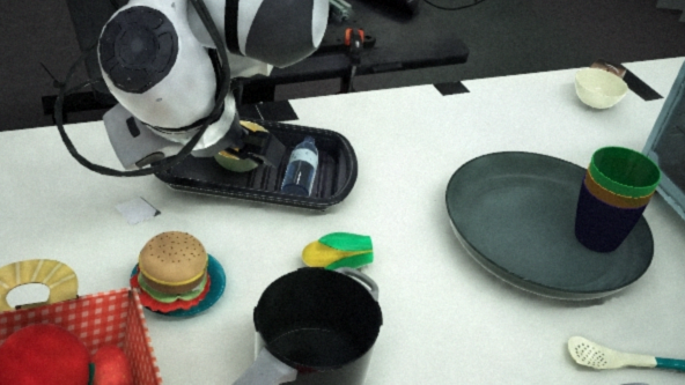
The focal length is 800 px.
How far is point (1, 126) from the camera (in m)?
2.28
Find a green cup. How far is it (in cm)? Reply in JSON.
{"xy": [604, 167], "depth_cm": 96.4}
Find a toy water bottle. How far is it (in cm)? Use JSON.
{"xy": [304, 176], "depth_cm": 96.9}
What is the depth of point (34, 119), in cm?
232.7
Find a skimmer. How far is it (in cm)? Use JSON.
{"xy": [611, 362], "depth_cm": 83.3}
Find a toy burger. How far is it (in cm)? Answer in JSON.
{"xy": [175, 275], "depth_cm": 78.4}
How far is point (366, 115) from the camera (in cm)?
115.7
